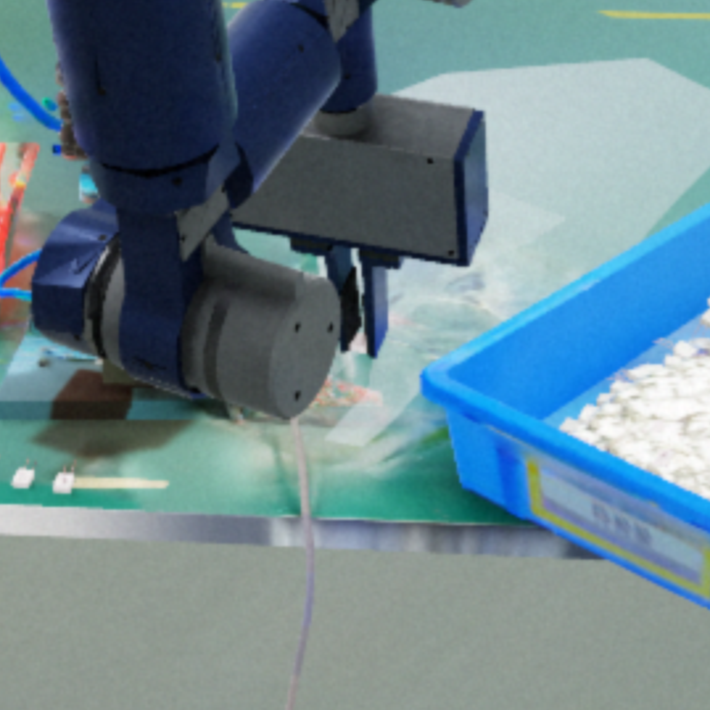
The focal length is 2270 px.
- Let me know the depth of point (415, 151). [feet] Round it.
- 4 feet
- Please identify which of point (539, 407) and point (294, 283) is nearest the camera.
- point (294, 283)
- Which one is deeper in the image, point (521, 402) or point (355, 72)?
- point (521, 402)
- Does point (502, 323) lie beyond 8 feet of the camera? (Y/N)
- N
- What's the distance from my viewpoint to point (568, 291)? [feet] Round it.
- 5 feet
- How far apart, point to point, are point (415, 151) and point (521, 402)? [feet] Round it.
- 1 foot
